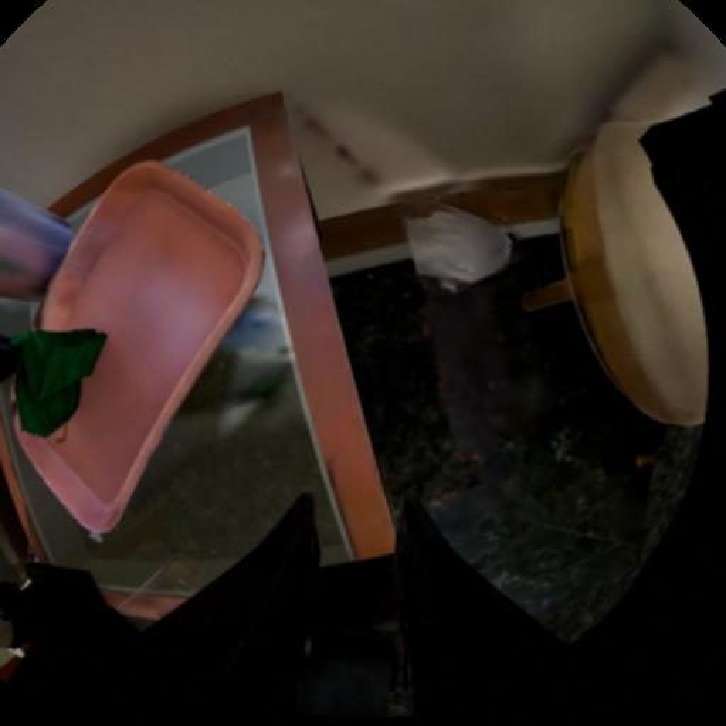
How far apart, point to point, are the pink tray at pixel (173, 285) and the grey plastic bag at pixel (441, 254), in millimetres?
520 mm.
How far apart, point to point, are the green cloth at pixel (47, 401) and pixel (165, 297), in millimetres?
170 mm.
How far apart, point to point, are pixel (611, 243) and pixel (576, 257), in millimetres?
63 mm.
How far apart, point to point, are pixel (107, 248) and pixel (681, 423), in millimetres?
877 mm.
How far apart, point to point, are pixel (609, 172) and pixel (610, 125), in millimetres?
183 mm.
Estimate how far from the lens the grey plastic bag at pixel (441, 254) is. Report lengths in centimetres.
64.3 cm.
